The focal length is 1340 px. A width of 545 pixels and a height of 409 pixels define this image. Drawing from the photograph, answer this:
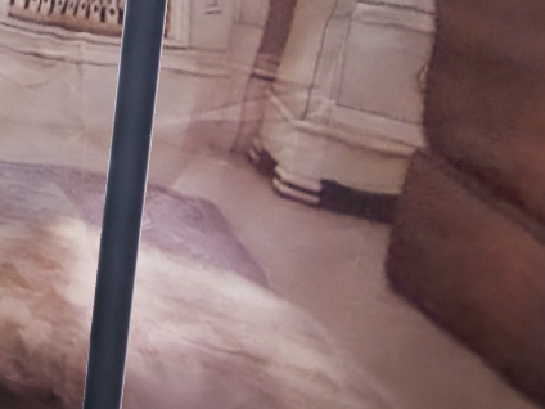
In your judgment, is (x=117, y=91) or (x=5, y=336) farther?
(x=5, y=336)

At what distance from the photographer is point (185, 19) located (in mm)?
941

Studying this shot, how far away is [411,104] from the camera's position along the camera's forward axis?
0.86 meters

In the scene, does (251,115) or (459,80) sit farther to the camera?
(251,115)

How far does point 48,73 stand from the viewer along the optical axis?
0.97 metres

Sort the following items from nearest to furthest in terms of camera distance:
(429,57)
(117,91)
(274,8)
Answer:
(117,91) → (429,57) → (274,8)

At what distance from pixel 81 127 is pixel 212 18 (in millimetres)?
131

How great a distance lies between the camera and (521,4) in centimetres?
82.1

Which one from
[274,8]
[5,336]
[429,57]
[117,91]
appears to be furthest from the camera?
[5,336]

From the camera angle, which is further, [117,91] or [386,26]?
[386,26]

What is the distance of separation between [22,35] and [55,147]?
0.278ft

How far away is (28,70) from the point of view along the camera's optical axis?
0.98 m

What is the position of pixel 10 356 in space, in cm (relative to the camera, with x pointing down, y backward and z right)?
(11.8, -102.8, -20.2)

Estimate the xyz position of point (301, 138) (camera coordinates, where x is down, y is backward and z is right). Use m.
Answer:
(-0.044, -0.890, 0.019)

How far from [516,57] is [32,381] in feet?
1.45

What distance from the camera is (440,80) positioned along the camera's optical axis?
2.795 feet

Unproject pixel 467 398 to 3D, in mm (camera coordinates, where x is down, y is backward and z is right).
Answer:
(127, -876, 128)

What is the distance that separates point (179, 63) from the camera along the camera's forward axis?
0.95 meters

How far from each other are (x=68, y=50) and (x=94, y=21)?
1.20 inches

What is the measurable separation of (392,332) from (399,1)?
213mm

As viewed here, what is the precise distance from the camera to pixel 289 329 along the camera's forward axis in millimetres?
899

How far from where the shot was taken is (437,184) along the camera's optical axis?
857 millimetres

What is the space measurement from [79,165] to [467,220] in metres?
0.31
